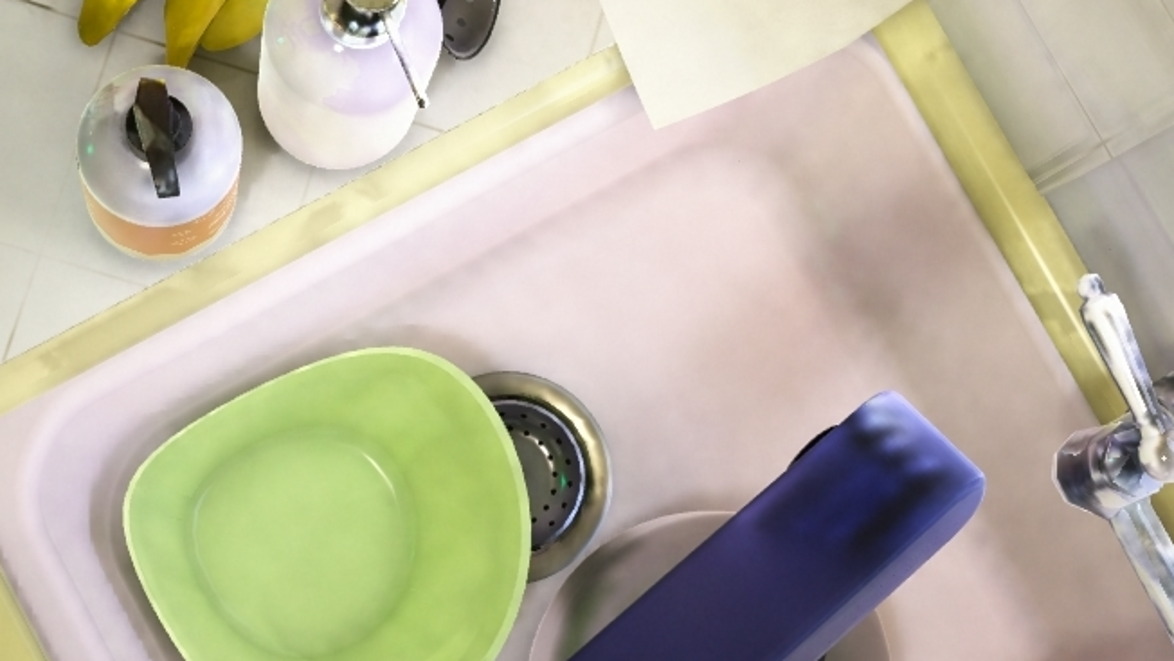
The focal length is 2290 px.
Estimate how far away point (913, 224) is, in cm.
117.6
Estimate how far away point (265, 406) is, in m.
1.168
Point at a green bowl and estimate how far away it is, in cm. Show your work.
Pixel: (290, 507)
Edge pixels: (122, 507), (529, 507)
Apparent size = 529 − 122 = 407 px
Actual size ≈ 20.0 cm
Depth = focal length × actual size / apparent size = 2290 × 20.0 / 407 = 112.5 cm
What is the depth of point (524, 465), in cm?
125.3
